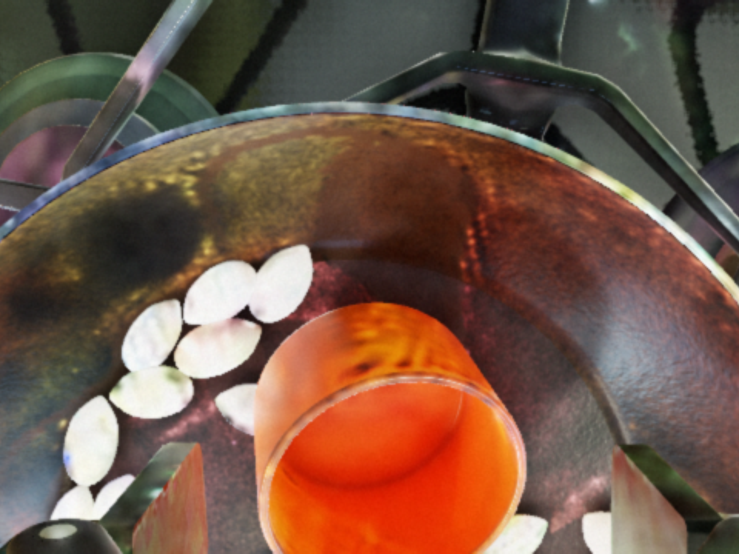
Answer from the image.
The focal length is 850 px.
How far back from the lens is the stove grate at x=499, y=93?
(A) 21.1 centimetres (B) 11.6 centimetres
(A) 21.1 centimetres
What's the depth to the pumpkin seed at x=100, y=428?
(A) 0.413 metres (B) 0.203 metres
(B) 0.203 metres
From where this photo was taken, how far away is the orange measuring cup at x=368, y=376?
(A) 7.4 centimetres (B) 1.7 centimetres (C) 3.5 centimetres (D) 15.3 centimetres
(D) 15.3 centimetres
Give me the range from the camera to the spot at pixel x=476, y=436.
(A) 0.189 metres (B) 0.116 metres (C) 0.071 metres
(A) 0.189 metres
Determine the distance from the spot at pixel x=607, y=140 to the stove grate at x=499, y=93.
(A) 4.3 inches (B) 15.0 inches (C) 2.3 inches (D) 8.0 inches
(C) 2.3 inches
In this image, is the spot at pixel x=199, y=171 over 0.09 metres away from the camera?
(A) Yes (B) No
(A) Yes
